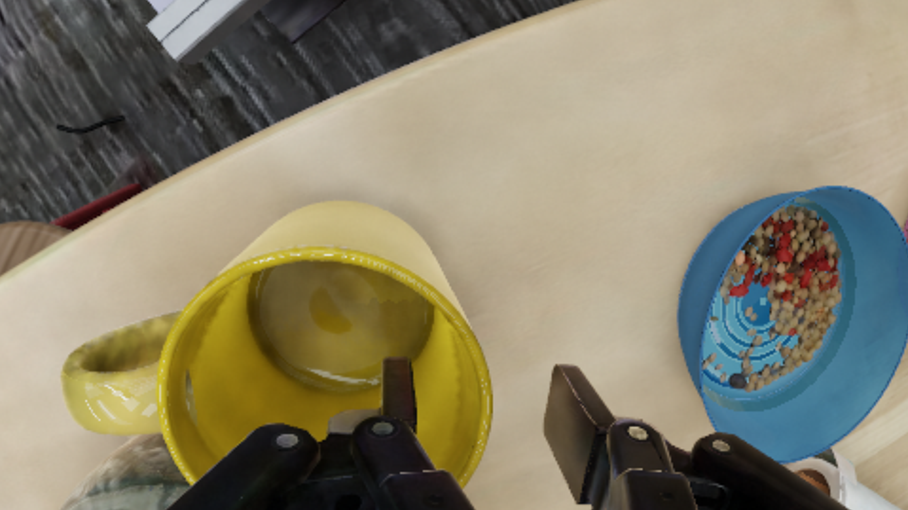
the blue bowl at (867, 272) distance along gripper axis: 66 millimetres
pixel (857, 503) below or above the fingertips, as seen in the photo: Below
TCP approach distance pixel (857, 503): 36 millimetres
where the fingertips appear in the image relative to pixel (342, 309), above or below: Below
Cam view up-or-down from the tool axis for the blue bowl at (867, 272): Up
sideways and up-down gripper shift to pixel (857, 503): Right: 208 millimetres, down: 90 millimetres
